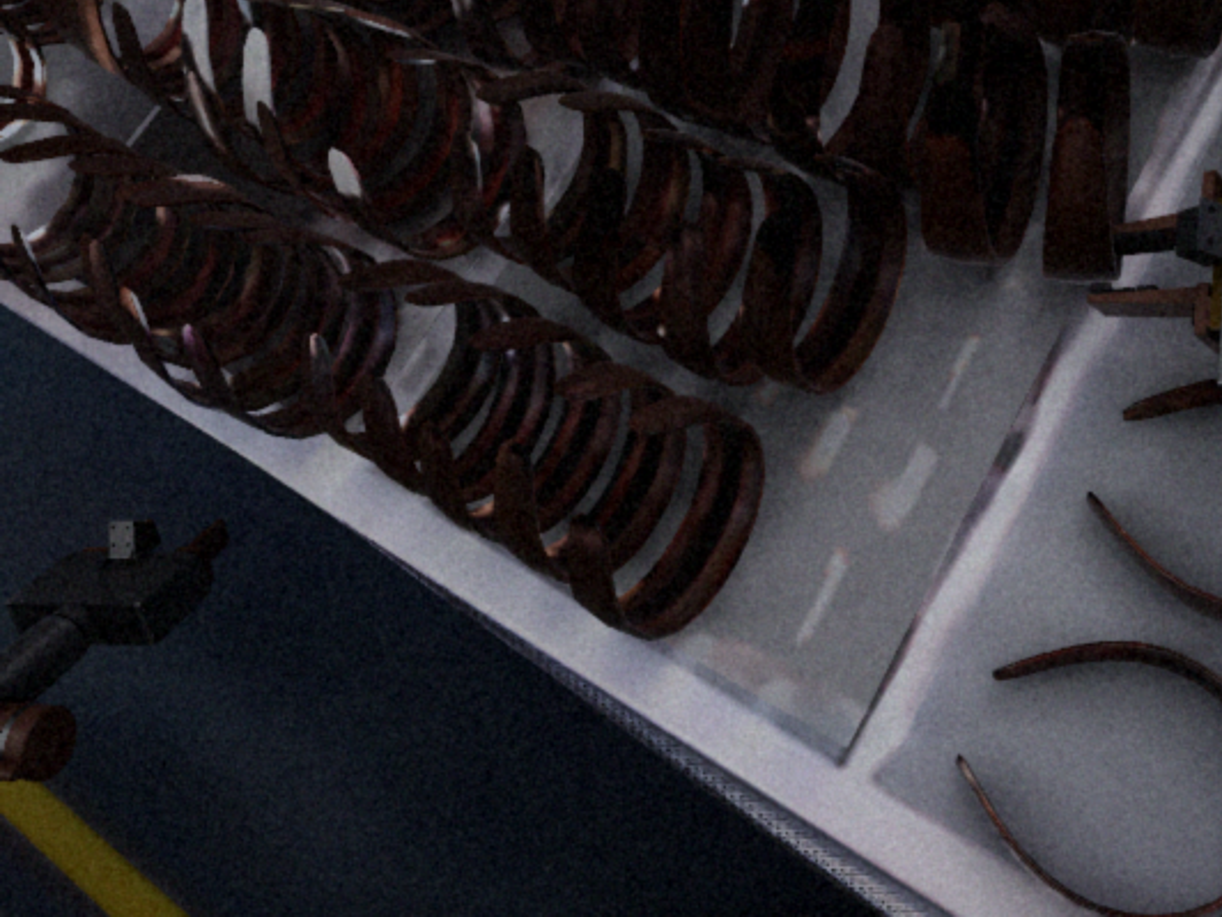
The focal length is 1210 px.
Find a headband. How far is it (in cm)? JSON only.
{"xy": [1101, 111], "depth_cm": 72.6}
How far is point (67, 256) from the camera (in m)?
0.96
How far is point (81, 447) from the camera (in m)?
1.86
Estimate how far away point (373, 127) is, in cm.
93.2
